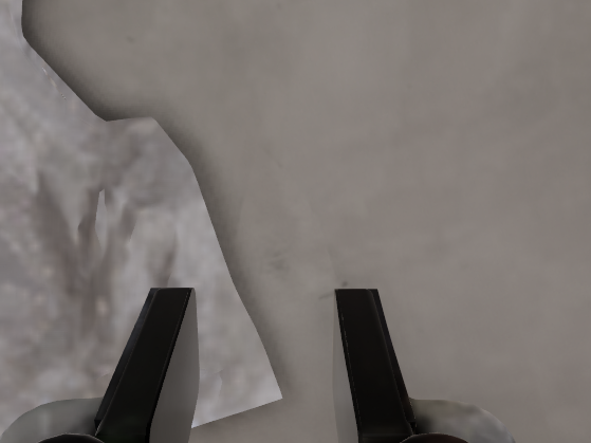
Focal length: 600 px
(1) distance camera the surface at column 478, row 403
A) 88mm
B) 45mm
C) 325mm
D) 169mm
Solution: D
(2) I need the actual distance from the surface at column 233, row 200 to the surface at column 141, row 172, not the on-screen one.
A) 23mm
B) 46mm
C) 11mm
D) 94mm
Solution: A
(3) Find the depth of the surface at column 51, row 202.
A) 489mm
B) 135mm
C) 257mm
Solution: B
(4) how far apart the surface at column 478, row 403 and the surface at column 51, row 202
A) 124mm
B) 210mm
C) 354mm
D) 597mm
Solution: A
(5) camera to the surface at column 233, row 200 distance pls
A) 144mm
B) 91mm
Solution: A
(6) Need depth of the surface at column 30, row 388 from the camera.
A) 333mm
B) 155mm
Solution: B
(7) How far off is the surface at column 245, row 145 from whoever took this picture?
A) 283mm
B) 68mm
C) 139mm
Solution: C
